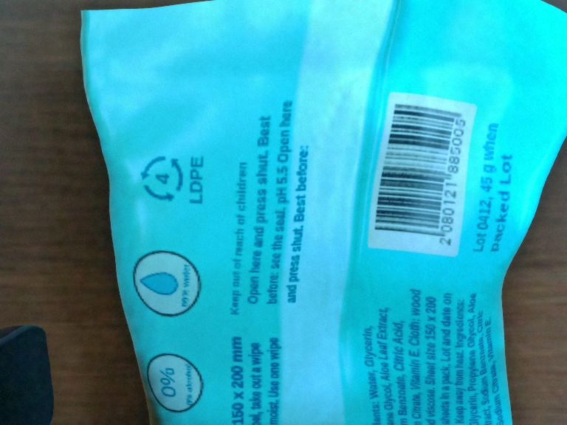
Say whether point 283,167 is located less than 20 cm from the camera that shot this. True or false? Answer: true
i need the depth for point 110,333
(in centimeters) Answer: 13.9
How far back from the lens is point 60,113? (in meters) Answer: 0.125
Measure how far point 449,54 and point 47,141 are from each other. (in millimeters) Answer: 75
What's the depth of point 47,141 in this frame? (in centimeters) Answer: 12.7
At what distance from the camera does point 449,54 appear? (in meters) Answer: 0.104
